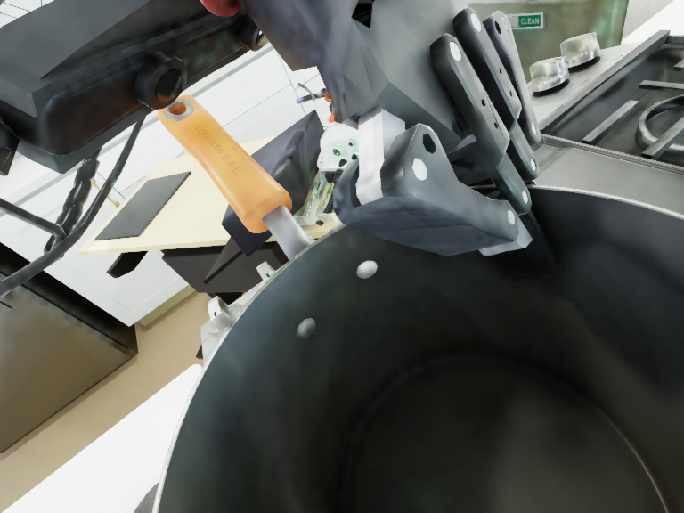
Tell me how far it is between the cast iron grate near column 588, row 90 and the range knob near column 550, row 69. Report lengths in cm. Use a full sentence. The distance separating the cast iron grate near column 588, row 90 and the range knob near column 550, row 69 is roughly 9.1 cm.
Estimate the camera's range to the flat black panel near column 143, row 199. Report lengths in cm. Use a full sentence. The distance between the lens and the flat black panel near column 143, row 199 is 129.0 cm.
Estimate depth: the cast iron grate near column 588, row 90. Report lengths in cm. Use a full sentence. The distance between the lens and the cast iron grate near column 588, row 90 is 45.3 cm.
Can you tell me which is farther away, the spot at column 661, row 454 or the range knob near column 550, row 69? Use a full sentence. Of the two, the spot at column 661, row 454 and the range knob near column 550, row 69, the farther is the range knob near column 550, row 69.
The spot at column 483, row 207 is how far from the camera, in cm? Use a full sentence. Relative to the camera, the spot at column 483, row 207 sits at a depth of 10.4 cm.
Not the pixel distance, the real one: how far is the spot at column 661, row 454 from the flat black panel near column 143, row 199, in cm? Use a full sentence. The flat black panel near column 143, row 199 lies at a distance from the spot at column 661, row 454 of about 146.2 cm.
